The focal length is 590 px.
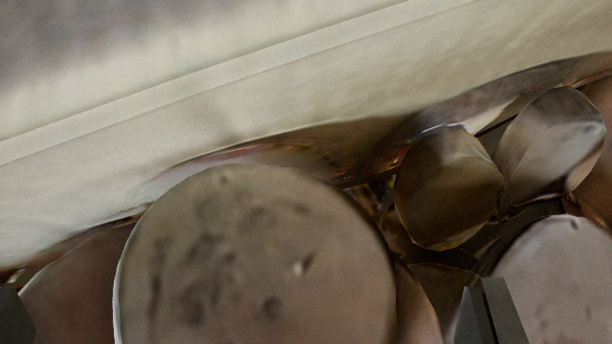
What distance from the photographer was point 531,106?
0.177 metres

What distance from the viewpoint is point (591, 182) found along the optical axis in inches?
8.01

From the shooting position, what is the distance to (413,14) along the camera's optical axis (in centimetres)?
8.8

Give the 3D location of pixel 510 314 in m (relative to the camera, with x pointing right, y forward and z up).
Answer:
(0.034, 0.100, -0.024)

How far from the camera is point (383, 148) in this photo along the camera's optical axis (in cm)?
18.0

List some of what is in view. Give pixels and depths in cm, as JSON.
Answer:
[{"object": "wooden disc", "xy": [448, 176], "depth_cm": 17.2}]

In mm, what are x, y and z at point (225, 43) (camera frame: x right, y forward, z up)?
(-12, 87, 19)

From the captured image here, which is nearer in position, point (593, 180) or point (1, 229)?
point (1, 229)

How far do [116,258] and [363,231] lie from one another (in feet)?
0.218

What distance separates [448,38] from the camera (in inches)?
4.25

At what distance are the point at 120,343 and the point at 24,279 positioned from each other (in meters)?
0.093

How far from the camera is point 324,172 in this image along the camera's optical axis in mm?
190

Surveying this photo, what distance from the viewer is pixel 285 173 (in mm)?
138

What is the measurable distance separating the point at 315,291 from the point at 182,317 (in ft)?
0.096

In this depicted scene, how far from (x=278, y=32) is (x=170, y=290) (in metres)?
0.063

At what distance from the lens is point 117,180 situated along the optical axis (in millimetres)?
129

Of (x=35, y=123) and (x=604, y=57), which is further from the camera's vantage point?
(x=604, y=57)

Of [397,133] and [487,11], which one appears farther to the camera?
[397,133]
